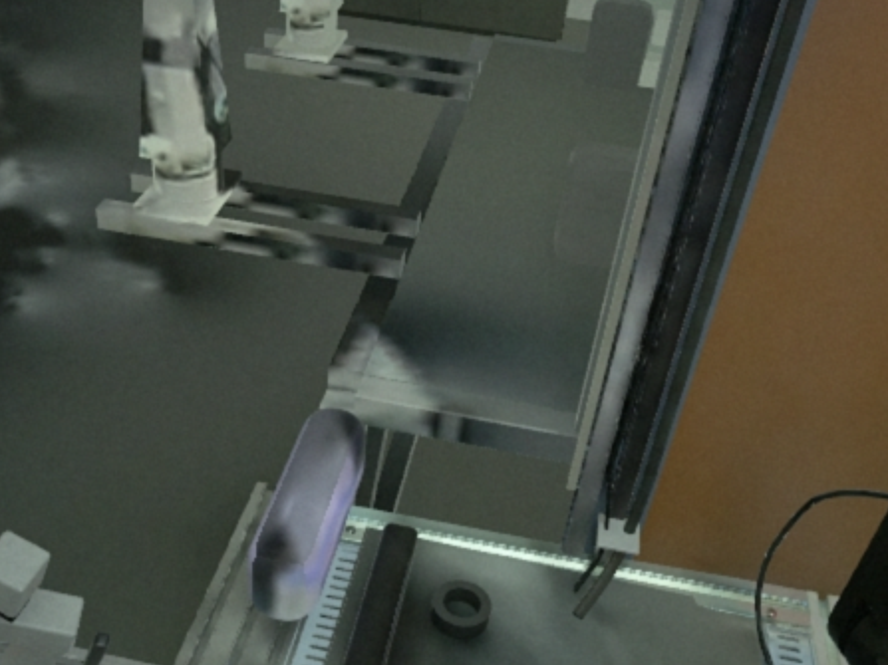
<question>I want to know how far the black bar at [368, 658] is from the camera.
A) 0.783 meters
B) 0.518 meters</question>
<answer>A</answer>
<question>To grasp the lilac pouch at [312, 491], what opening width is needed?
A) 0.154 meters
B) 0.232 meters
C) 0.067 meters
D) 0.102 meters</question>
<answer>C</answer>
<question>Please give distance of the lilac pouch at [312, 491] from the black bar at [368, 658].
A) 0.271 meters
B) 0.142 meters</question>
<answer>B</answer>
